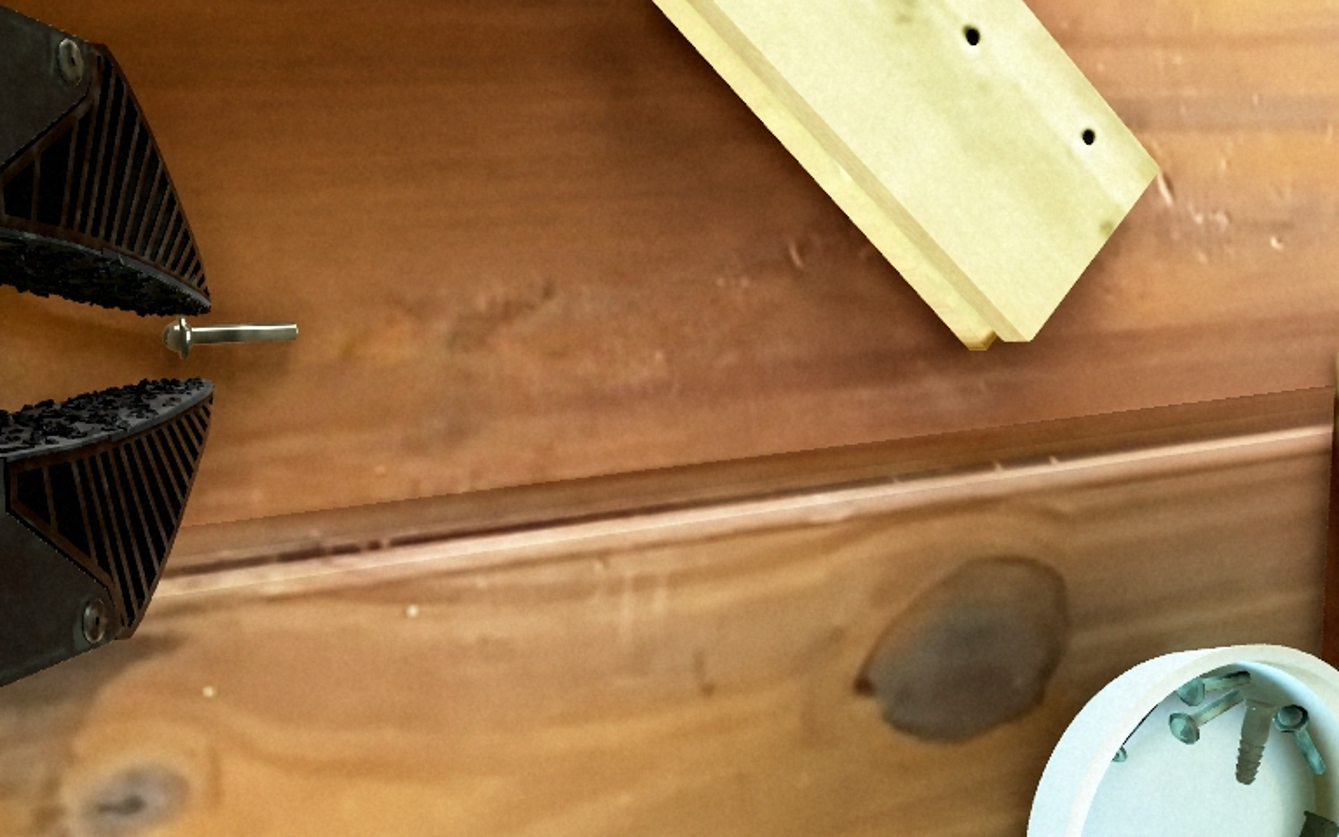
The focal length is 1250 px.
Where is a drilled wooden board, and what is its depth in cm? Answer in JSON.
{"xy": [865, 208], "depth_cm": 26.2}
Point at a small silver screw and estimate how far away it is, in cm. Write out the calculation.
Position in the image: (182, 335)
Endpoints: (162, 337), (298, 337)
Size in pixels = 298 − 162 = 136 px
Physical size ≈ 2.3 cm
Distance = focal length × physical size / size in pixels = 1250 × 2.3 / 136 = 21.1 cm
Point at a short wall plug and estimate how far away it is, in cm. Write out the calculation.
Position in the image: (1249, 755)
Endpoints: (1248, 784), (1262, 701)
Size in pixels = √((1262 − 1248)² + (784 − 701)²) = 84 px
Physical size ≈ 2.1 cm
Distance = focal length × physical size / size in pixels = 1250 × 2.1 / 84 = 31.2 cm
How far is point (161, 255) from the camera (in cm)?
16.9
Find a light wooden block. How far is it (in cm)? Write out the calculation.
Position in the image: (975, 108)
Endpoints: (851, 177), (1030, 10)
Size in pixels = √((1030 − 851)² + (177 − 10)²) = 245 px
Physical size ≈ 5.3 cm
Distance = focal length × physical size / size in pixels = 1250 × 5.3 / 245 = 27.0 cm
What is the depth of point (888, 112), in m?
0.25
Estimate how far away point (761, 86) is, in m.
0.25
